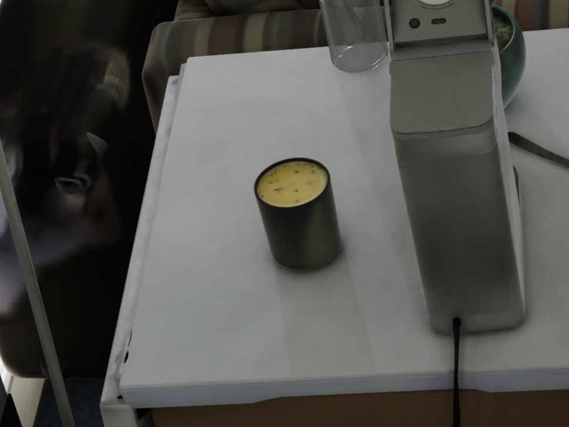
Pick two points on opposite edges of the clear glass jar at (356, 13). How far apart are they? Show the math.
Physical size: about 7.4 cm
Opposite edges: (323, 19), (380, 9)
Size in the image = sqrt((380 - 323)^2 + (19 - 9)^2) = 58 px
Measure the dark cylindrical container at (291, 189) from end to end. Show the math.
Physical size: about 13.0 cm
Opposite edges: (285, 158), (313, 268)
Size in the image = sqrt((313 - 285)^2 + (268 - 158)^2) = 114 px
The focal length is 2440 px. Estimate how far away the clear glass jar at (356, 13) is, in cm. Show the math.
Depth = focal length * physical size / size in the image = 2440 * 7.4 / 58 = 311.3 cm
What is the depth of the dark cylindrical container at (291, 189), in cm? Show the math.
Depth = focal length * physical size / size in the image = 2440 * 13.0 / 114 = 278.2 cm
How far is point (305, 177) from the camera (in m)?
2.82
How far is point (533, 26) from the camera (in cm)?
319.4
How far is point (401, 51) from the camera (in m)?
2.64
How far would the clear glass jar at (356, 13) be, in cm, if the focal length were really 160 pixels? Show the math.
Depth = focal length * physical size / size in the image = 160 * 7.4 / 58 = 20.4 cm
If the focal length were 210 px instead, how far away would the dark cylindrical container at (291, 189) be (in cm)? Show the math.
Depth = focal length * physical size / size in the image = 210 * 13.0 / 114 = 23.9 cm
